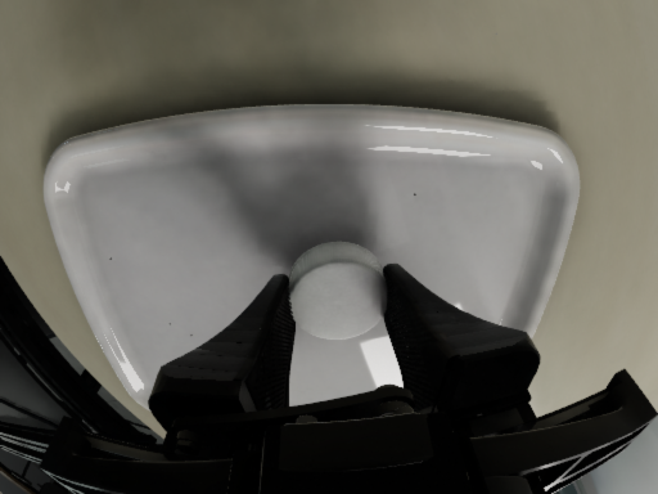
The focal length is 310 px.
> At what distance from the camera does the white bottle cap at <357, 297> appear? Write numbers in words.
One hundred seventeen millimetres.
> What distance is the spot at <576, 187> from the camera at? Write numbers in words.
One hundred eleven millimetres.
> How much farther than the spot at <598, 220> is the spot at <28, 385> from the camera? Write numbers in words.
Eighty-five millimetres.
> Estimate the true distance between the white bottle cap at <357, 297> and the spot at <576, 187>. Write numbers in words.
One hundred thirteen millimetres.
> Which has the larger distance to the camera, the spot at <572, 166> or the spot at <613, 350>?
The spot at <613, 350>.
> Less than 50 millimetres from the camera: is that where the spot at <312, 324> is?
No.
